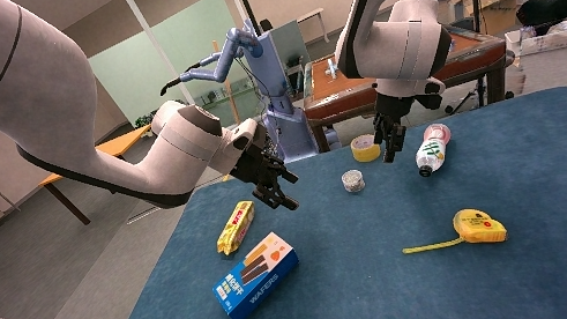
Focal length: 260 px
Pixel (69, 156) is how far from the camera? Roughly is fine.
27 centimetres.

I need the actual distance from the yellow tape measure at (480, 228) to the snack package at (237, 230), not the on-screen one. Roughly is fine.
61 centimetres.

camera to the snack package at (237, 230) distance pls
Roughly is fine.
82 centimetres.

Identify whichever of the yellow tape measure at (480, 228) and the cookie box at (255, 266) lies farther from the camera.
The cookie box.

